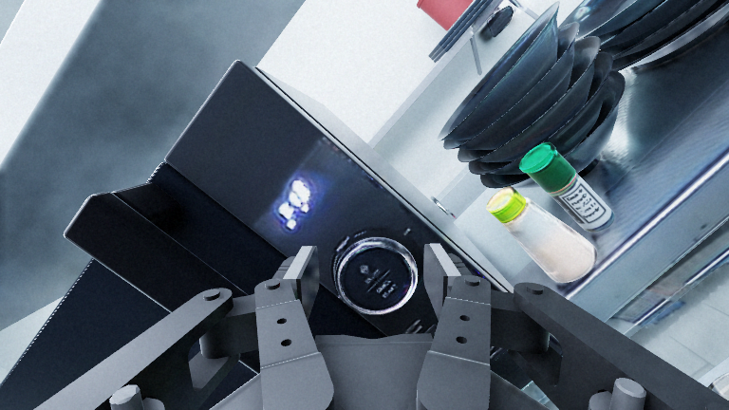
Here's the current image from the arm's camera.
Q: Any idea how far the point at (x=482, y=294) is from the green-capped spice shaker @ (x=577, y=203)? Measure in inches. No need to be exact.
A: 8 inches
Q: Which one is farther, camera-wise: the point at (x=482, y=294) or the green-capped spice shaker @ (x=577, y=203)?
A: The green-capped spice shaker @ (x=577, y=203)
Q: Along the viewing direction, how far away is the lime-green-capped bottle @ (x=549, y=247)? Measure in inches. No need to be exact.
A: 10 inches
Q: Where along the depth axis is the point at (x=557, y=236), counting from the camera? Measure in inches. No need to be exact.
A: 10 inches
